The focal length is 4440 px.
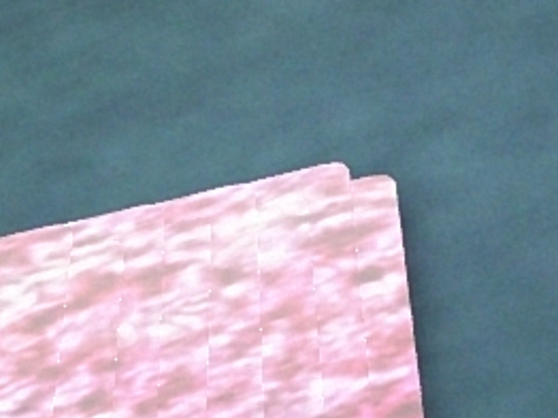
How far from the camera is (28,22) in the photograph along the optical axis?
1.944ft

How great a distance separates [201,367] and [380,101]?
68mm

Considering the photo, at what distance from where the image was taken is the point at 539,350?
18.72 inches

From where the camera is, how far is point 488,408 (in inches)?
18.40

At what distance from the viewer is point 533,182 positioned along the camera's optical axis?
0.512m

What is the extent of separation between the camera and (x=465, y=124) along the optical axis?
530 mm

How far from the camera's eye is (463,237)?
504 millimetres

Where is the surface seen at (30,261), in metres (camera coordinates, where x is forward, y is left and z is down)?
(0.520, 0.029, 0.006)

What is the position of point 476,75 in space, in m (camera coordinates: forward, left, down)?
(0.541, -0.024, -0.016)

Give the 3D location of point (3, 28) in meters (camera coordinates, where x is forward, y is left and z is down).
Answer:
(0.593, 0.037, -0.024)

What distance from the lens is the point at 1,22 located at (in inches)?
23.42

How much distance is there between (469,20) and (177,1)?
0.048m

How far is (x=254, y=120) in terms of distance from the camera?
1.793ft

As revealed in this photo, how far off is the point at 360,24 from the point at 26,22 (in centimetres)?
5.3

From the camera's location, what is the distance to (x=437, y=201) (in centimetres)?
51.4
